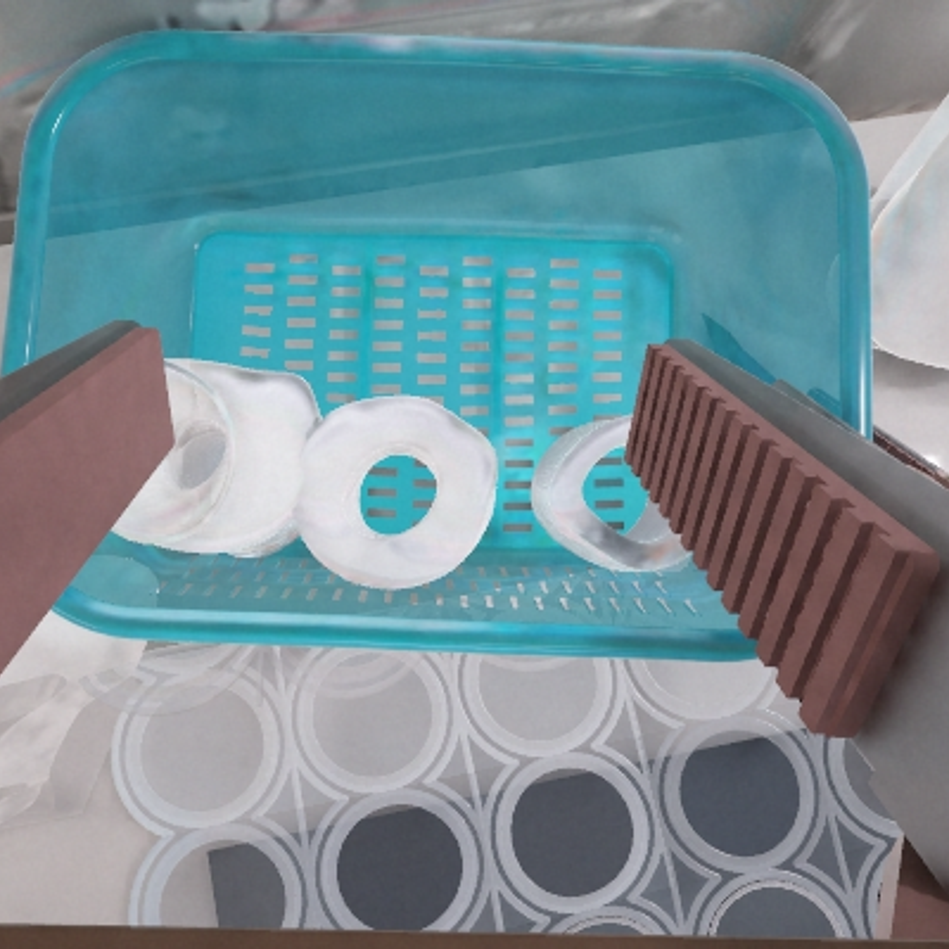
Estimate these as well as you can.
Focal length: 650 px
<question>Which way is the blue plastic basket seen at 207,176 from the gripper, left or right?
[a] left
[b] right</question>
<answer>[a] left</answer>
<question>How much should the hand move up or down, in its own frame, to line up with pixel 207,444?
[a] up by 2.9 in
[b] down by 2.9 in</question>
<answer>[b] down by 2.9 in</answer>
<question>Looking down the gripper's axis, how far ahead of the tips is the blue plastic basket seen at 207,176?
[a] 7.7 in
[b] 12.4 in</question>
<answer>[a] 7.7 in</answer>
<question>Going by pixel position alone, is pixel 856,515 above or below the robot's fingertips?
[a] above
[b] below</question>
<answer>[b] below</answer>
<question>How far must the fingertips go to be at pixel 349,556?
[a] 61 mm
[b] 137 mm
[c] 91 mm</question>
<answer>[b] 137 mm</answer>
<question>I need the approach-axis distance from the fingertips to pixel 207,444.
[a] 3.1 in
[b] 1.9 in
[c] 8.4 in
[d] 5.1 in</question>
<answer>[d] 5.1 in</answer>
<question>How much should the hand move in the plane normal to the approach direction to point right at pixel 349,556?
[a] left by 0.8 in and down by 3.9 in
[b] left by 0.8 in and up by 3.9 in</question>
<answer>[a] left by 0.8 in and down by 3.9 in</answer>
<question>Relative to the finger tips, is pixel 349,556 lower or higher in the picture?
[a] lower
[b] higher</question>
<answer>[a] lower</answer>
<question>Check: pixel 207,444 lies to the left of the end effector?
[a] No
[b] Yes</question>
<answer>[b] Yes</answer>
